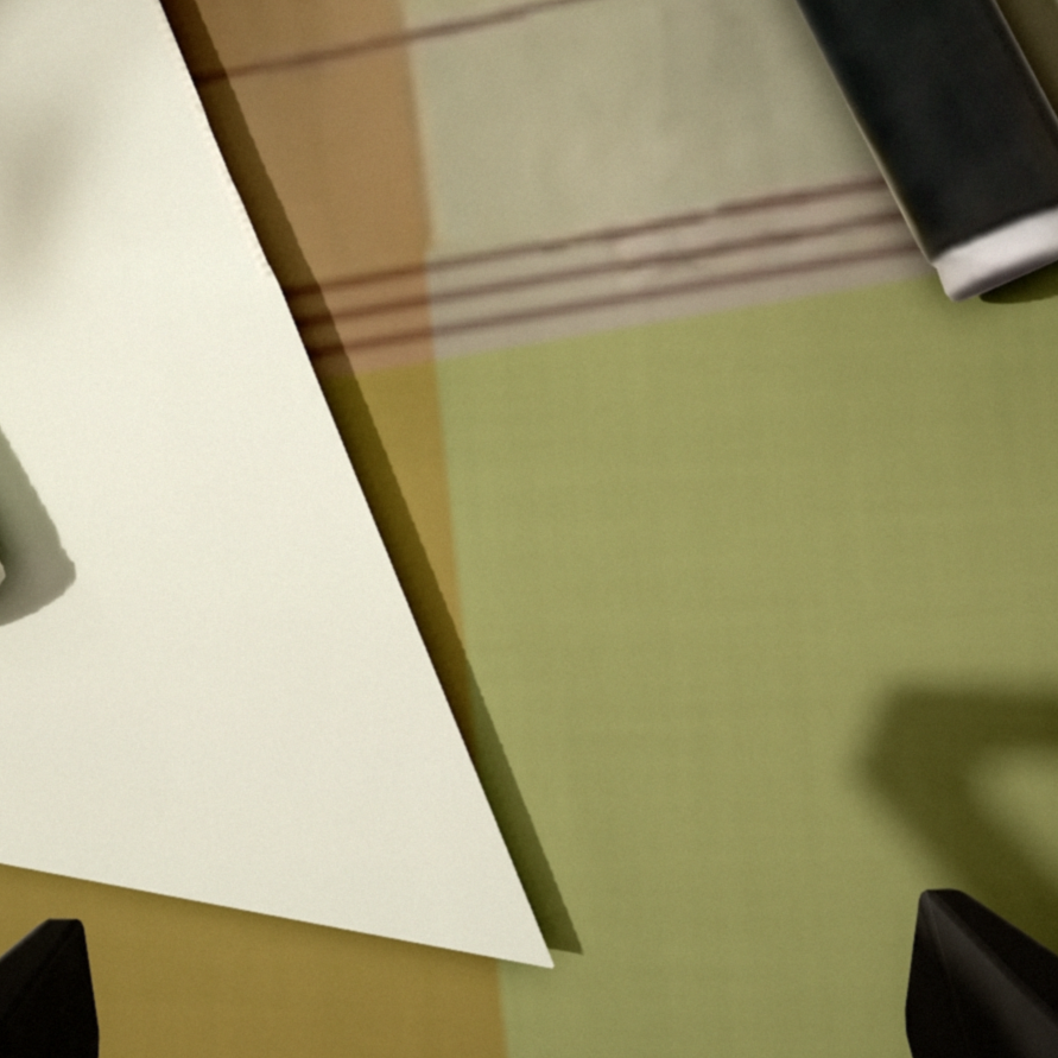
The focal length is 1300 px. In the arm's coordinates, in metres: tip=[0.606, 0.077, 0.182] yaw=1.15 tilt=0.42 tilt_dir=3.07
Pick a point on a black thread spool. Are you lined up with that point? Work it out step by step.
Black thread spool: at (987, 189)
Going straight down, the gripper lands at: (568, 720)
Offset right in the image ≈ 0.057 m
Offset up in the image ≈ 0.071 m
Image right, in the arm's axes = (cos(yaw), sin(yaw)) = (cos(1.15), sin(1.15)) = (0.408, 0.913)
Image up, in the arm's axes = (-sin(yaw), cos(yaw)) = (-0.913, 0.408)
Move = offset right · image right + offset up · image up = 0.057 · (0.408, 0.913) + 0.071 · (-0.913, 0.408) = (-0.042, 0.081) m
New position = tip + move = (0.606, 0.077) + (-0.042, 0.081) = (0.564, 0.158) m
Length of the move = √((-0.042)² + 0.081²) = 0.091 m
Lined up (within 0.02 m)? 0.091 ≥ 0.02, so no
